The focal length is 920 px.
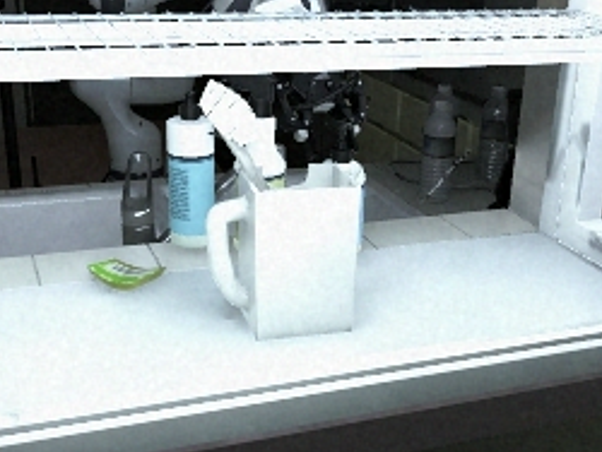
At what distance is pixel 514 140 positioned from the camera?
5.268ft

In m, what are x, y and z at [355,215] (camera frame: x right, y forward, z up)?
(0.059, 1.000, 0.011)

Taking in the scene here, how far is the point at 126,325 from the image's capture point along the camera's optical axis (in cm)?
105.0

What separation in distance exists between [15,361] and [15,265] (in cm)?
27.2

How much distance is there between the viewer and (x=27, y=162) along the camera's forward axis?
8.777ft

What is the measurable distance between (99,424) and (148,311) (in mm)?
268

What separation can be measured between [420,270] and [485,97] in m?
1.648

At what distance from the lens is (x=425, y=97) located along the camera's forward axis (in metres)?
2.931

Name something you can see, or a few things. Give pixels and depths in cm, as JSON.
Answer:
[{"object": "soap bottle", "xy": [191, 186], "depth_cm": 124.6}, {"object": "small green dish accessory", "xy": [111, 275], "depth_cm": 114.3}, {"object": "white jug", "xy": [280, 292], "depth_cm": 100.9}, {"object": "white dish brush", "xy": [229, 111], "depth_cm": 102.0}]

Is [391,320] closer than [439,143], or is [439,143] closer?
[391,320]

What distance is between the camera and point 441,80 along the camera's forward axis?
9.819ft

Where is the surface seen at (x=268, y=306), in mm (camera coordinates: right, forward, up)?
(-36, 1011, -89)

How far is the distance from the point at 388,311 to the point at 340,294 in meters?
0.101

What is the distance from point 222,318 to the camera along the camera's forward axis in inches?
42.28

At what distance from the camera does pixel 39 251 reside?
1.797m

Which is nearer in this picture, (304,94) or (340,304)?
(340,304)

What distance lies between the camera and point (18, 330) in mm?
1032
